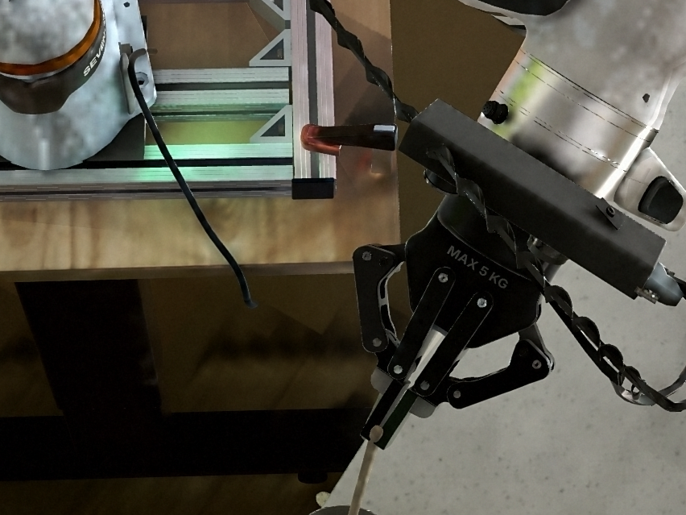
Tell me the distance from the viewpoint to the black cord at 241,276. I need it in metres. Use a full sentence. The camera depth at the black cord at 241,276 is 1.75 m.
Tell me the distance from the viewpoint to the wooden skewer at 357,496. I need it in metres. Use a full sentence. The camera depth at the wooden skewer at 357,496 is 1.18 m.
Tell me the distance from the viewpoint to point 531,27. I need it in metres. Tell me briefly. The camera depth at point 531,27 is 1.05 m.
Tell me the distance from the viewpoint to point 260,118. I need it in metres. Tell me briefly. The camera depth at point 260,118 is 1.80 m.
